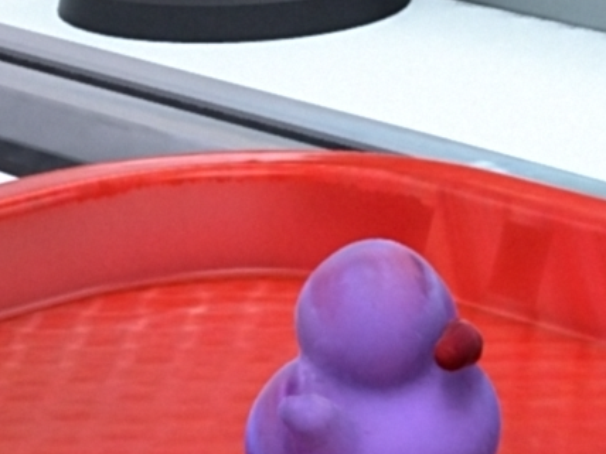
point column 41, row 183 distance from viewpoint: 24.0 in
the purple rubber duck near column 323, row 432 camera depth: 19.3 in
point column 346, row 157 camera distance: 24.4 in
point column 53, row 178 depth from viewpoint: 24.1 in
